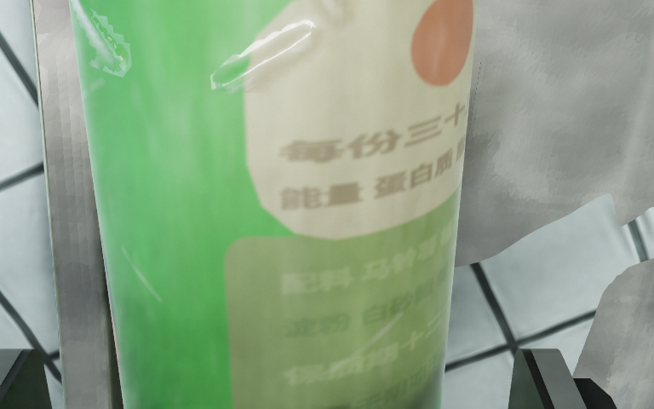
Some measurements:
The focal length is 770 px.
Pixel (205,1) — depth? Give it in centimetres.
Roughly 9.7 cm.
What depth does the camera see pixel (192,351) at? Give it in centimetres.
12.3 cm.
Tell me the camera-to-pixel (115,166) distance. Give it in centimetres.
11.7 cm.
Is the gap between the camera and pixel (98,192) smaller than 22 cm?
Yes.
